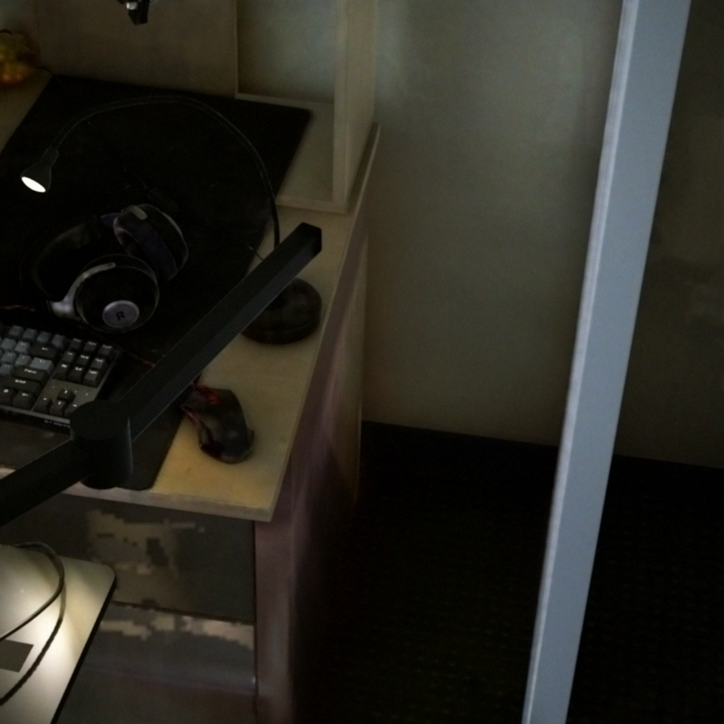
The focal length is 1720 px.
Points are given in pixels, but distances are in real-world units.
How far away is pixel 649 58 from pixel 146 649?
60.82 inches

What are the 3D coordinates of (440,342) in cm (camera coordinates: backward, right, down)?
(-288.5, 13.3, -3.3)

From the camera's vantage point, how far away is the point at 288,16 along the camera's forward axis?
2.529m

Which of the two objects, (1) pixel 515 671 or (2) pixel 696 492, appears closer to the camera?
(1) pixel 515 671

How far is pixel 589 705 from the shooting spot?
2.681m

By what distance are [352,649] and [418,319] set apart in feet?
1.818

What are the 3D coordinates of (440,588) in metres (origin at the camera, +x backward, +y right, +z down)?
(-2.850, 0.130, 0.376)

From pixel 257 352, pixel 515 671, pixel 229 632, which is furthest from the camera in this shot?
pixel 515 671

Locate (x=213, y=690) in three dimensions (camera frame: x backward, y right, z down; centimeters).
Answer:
(-245.9, -21.3, 47.1)

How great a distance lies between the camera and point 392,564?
9.474 ft

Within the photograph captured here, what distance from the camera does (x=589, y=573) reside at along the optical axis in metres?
1.402

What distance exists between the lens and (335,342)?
242.1 centimetres

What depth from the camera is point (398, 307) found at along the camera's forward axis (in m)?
2.852

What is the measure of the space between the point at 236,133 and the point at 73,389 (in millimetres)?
366

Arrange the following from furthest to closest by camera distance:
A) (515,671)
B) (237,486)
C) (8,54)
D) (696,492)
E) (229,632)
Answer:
1. (696,492)
2. (515,671)
3. (8,54)
4. (229,632)
5. (237,486)

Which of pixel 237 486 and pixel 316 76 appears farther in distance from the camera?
pixel 316 76

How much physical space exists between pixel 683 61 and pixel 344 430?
75.6 cm

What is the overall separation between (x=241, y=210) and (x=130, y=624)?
1.960 feet

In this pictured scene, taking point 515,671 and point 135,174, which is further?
point 515,671

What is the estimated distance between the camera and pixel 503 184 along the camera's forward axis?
8.724 ft

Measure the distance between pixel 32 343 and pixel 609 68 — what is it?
947 mm

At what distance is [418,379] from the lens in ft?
9.667

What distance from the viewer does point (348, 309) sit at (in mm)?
2523
